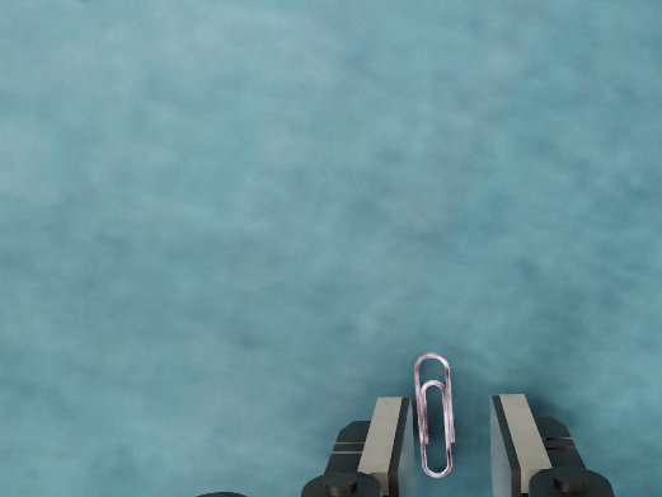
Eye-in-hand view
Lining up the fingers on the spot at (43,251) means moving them 0.09 m to the left and 0.04 m up.
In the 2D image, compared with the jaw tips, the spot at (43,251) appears higher.
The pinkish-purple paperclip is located 0.02 m from the end effector's fingertips.
